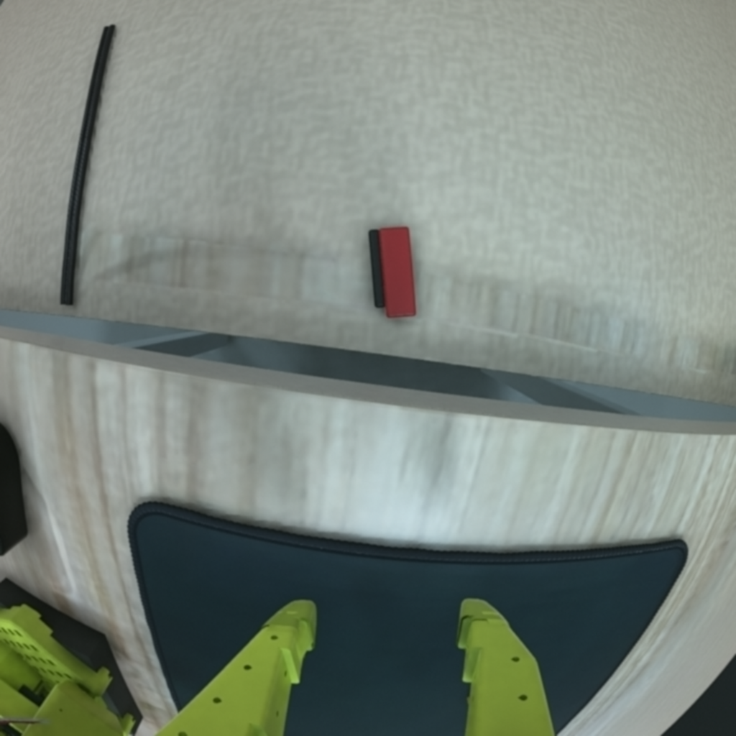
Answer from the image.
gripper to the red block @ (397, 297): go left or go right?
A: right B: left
A
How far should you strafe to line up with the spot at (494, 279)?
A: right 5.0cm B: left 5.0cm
A
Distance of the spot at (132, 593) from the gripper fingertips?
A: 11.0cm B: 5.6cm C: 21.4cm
A
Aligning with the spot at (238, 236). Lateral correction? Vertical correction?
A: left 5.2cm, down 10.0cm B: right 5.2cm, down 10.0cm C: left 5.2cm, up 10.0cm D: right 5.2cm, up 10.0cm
C
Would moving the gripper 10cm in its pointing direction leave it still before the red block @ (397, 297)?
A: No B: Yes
A
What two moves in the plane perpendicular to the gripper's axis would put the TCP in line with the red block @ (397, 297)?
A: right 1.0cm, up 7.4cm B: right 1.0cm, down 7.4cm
A
